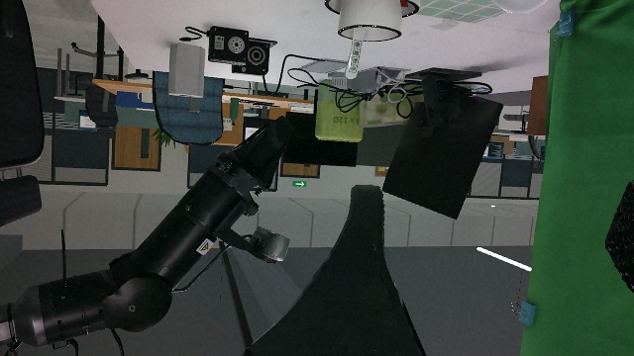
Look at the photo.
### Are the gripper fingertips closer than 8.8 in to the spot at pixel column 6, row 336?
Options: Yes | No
No

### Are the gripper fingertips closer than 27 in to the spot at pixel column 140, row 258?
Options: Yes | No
Yes

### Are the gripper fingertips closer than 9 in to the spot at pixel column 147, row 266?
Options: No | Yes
No

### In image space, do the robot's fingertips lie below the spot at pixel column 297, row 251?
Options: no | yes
no

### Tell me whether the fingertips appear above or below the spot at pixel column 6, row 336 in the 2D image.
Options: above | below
above

